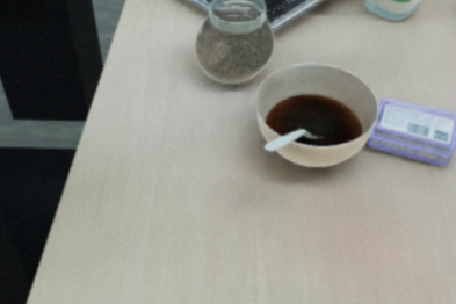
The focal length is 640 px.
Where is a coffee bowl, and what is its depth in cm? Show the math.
Location: (319, 101)
Edges: (258, 85), (367, 140)
Apparent span = √((367 − 258)² + (140 − 85)²) = 122 px
Real span ≈ 11.8 cm
Depth = focal length × real span ÷ apparent span = 640 × 11.8 ÷ 122 = 61.9 cm
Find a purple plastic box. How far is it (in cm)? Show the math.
Location: (420, 131)
Edges: (408, 157), (421, 104)
Apparent span = √((421 − 408)² + (157 − 104)²) = 55 px
Real span ≈ 5.8 cm
Depth = focal length × real span ÷ apparent span = 640 × 5.8 ÷ 55 = 67.5 cm
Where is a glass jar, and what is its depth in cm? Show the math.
Location: (248, 41)
Edges: (195, 37), (273, 37)
Apparent span = 273 − 195 = 78 px
Real span ≈ 8.7 cm
Depth = focal length × real span ÷ apparent span = 640 × 8.7 ÷ 78 = 71.4 cm
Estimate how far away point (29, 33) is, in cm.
100.4
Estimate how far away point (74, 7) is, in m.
1.01
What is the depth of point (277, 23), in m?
0.78
